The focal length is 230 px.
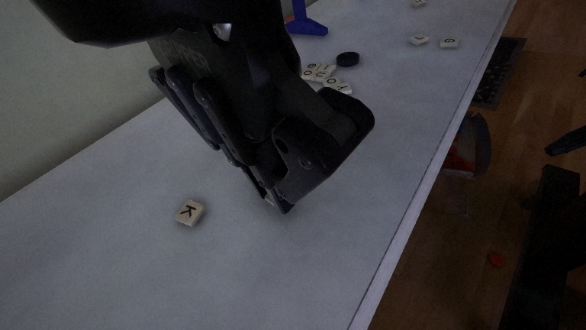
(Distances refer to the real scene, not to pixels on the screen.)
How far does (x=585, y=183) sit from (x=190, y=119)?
3.931ft

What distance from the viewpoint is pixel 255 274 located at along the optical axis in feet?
0.492

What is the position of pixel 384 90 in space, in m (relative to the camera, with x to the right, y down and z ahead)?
(0.103, -0.084, 0.256)

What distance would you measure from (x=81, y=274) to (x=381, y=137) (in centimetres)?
26.8

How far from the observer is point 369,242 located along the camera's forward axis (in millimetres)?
150

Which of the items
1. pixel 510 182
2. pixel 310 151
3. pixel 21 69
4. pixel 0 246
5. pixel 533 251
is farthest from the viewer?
pixel 510 182

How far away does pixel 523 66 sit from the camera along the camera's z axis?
3.942 ft

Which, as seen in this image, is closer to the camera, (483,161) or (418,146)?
(418,146)

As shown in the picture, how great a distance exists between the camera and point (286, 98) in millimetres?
70

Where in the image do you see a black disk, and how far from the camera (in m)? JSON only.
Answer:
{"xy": [352, 60], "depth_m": 0.299}

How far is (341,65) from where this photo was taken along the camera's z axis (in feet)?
1.000

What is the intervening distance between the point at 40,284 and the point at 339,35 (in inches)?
17.94

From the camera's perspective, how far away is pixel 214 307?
5.57 inches

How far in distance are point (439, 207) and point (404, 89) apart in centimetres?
70.1

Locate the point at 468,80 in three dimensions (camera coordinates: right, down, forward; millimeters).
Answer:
(186, -89, 241)

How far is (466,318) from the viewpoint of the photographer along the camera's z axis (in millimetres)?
584

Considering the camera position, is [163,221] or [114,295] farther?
[163,221]

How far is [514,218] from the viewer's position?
720mm

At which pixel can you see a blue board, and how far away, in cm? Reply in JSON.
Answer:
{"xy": [299, 9], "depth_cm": 38.0}
